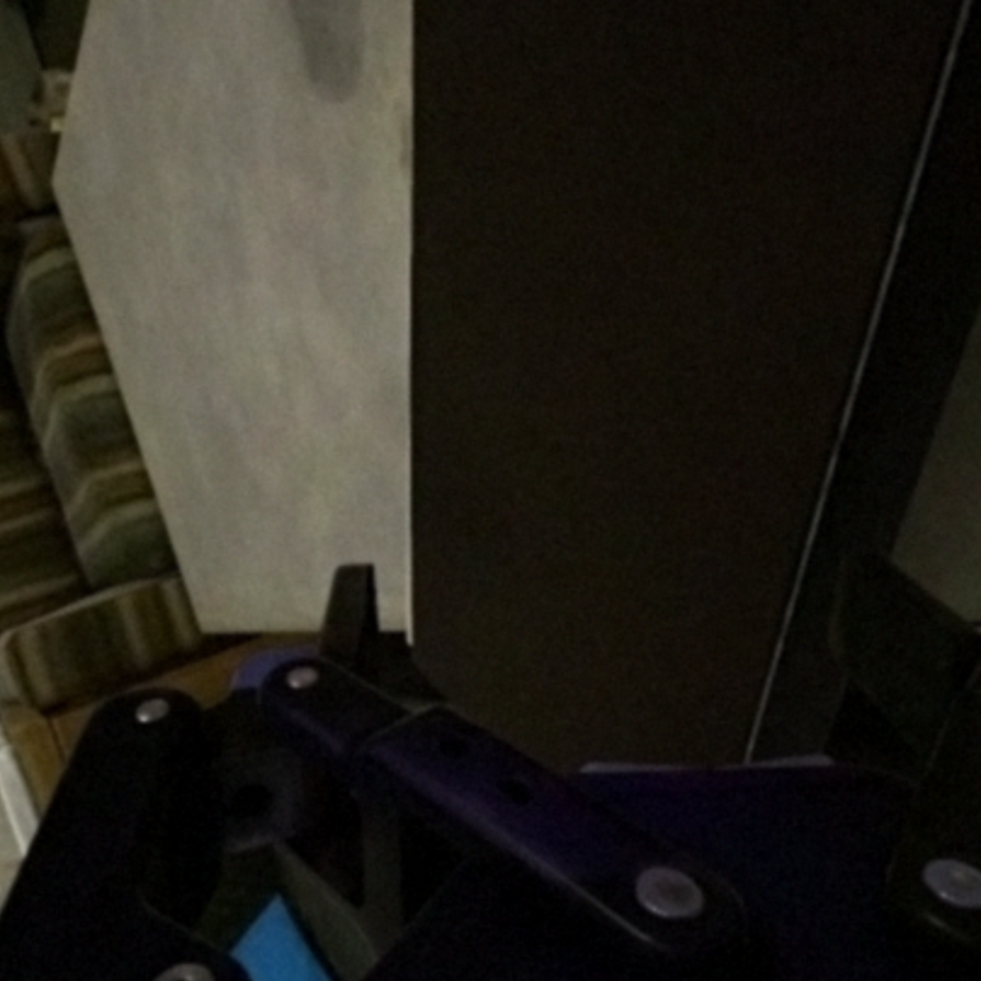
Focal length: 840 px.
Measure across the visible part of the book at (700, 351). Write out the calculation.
True size: about 15.3 cm
Edges: (408, 348), (963, 354)
Size in pixels = sqrt((963 - 408)^2 + (354 - 348)^2) = 555 px
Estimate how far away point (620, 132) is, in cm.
17.8
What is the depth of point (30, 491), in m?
1.638
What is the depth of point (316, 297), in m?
0.513
